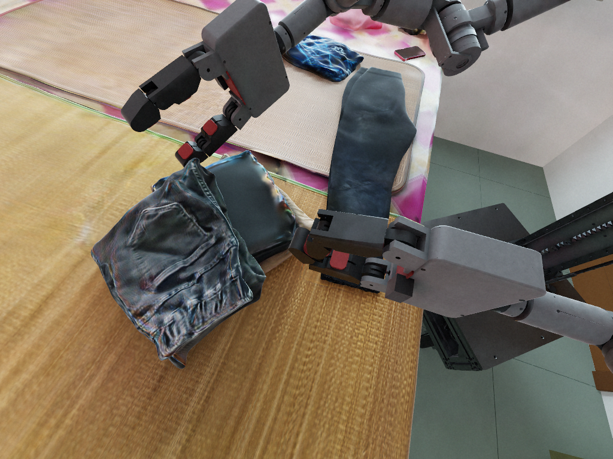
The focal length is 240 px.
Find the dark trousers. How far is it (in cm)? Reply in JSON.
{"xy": [363, 134], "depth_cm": 80.8}
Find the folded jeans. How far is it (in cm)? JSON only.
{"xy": [199, 267], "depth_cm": 43.2}
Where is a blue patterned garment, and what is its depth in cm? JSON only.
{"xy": [319, 53], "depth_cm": 96.6}
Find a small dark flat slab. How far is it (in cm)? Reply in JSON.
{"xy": [403, 53], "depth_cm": 111.4}
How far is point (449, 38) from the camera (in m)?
0.51
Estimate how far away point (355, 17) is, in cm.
118.0
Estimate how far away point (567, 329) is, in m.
0.28
